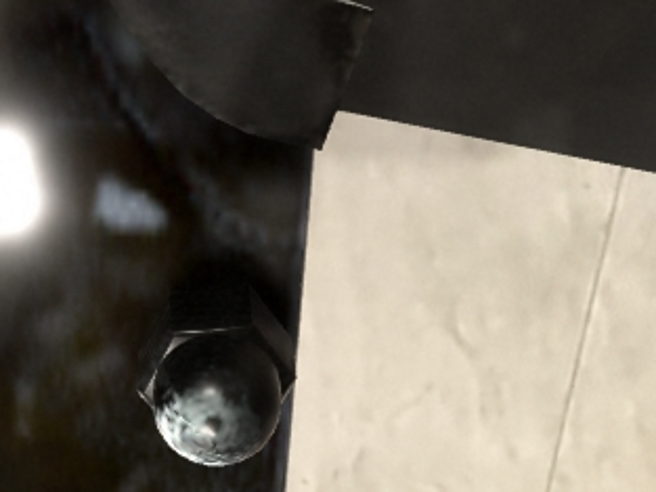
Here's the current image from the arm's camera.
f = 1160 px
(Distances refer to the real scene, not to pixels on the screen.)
Please give distance of the spot at pixel (229, 317) from the spot at pixel (304, 158).
About 2 cm.
The spot at pixel (49, 147) is how far from the camera?
About 14 cm.
depth of the spot at pixel (42, 233)
About 15 cm.
Of the spot at pixel (219, 490) and the cap nut at (231, 344), which one is farther from the camera?
The spot at pixel (219, 490).
distance camera the spot at pixel (304, 158)
About 15 cm.
Depth to the spot at pixel (246, 321), please.
About 15 cm.
How far away does the spot at pixel (286, 338) sit from the point where this was shot?
About 16 cm.
What depth would a depth sensor at the camera report for the spot at pixel (229, 317)?
About 15 cm.
